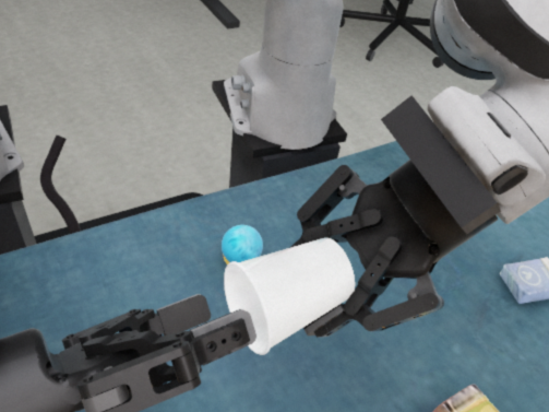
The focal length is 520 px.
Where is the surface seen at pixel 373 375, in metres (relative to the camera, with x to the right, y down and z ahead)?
(0.112, 0.191, 0.577)

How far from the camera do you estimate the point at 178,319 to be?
0.398m

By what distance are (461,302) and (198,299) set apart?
0.402 metres

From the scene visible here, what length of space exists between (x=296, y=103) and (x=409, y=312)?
488 millimetres

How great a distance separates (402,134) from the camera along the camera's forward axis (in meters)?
0.333

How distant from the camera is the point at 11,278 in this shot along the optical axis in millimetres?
623

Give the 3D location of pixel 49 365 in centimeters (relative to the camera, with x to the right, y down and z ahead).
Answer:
(-12.8, 9.1, 30.1)

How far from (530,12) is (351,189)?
0.177 metres

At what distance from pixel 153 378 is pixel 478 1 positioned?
303mm

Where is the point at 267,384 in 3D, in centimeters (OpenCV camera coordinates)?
(-0.7, 19.3, 55.8)

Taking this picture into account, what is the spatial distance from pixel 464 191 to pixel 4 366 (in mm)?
278

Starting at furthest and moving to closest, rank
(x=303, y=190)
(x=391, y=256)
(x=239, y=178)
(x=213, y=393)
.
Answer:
(x=239, y=178)
(x=303, y=190)
(x=213, y=393)
(x=391, y=256)

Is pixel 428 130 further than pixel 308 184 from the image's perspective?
No

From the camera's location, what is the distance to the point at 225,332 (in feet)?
1.016

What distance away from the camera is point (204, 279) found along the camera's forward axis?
649mm

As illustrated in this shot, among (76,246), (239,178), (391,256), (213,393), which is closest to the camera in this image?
(391,256)

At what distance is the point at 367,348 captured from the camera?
1.973ft

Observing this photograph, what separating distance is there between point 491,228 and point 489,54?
481mm

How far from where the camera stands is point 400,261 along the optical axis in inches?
15.11

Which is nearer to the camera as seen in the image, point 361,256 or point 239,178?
point 361,256

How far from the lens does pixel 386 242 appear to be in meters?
0.383

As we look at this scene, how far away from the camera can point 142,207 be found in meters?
1.577

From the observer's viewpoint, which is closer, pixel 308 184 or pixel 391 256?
pixel 391 256
